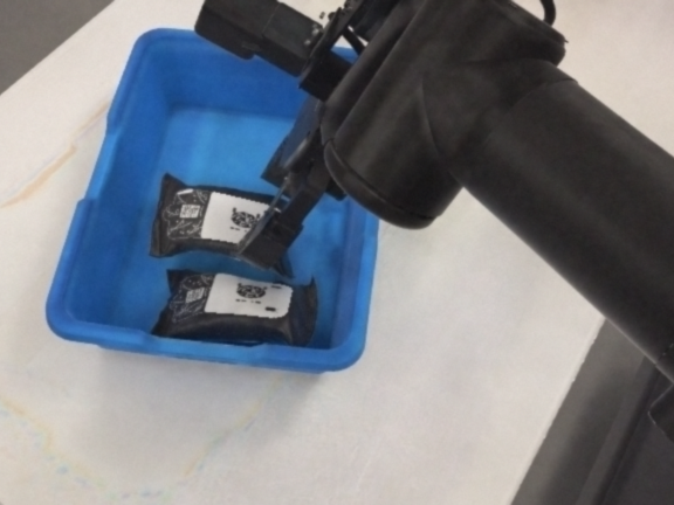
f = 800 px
Prompt: Tell me the distance from the viewpoint to the black packet @ 261,311. Round it.
Response: 24 inches

Prompt: Are the camera and pixel 482,400 separated by more than 19 inches?
Response: Yes

Prompt: the depth at pixel 294,458? Round it.
Response: 24 inches

Prompt: Depth-wise, which is further back, pixel 672,256 or pixel 43,253?
Response: Pixel 43,253

Prompt: Tell me if pixel 372,477 is nearer to the camera than 32 inches.
Response: Yes

